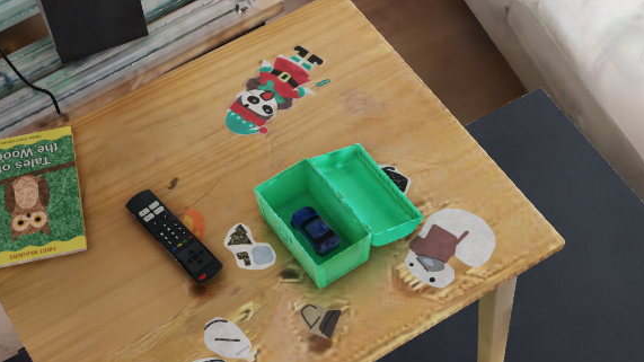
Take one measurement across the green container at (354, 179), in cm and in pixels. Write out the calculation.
Actual span: about 14.2 cm
Opposite edges: (306, 158), (368, 257)
Span in the image = sqrt((368 - 306)^2 + (257 - 158)^2) = 117 px
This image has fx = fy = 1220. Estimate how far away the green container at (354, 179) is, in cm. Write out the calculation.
Distance from the camera = focal length * actual span / span in the image = 1220 * 14.2 / 117 = 148.1 cm
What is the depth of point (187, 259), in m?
1.451
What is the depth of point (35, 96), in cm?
184.0
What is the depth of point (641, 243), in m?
2.033
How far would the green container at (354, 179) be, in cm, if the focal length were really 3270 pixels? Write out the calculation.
Distance from the camera = focal length * actual span / span in the image = 3270 * 14.2 / 117 = 396.9 cm
